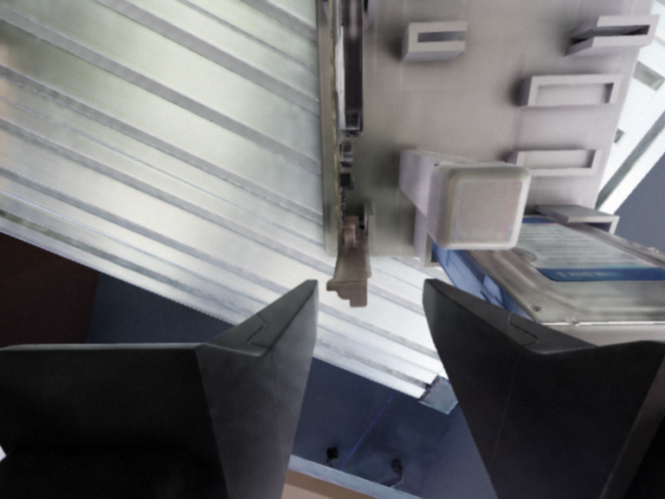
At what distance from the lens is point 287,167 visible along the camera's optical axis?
24.3 centimetres

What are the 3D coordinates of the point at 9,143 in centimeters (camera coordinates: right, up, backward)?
(-26.6, 8.8, -25.3)

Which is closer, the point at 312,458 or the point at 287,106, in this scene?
the point at 287,106

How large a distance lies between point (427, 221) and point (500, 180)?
0.103ft

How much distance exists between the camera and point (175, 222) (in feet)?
0.878

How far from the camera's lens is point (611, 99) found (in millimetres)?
190

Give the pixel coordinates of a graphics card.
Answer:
(345,80)

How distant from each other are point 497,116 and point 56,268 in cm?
134.6

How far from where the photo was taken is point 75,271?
1.128m

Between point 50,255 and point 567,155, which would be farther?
point 50,255

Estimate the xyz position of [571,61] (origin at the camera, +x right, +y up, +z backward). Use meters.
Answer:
(0.166, 0.130, -0.195)

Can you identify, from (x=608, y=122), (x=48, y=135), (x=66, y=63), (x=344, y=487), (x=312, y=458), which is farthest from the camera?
(x=312, y=458)

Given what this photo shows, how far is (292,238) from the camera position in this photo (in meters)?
0.265

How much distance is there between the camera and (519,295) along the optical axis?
12.0cm

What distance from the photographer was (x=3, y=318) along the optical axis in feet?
3.031

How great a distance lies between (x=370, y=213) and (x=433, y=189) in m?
0.098

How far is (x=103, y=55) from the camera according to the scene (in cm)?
22.4
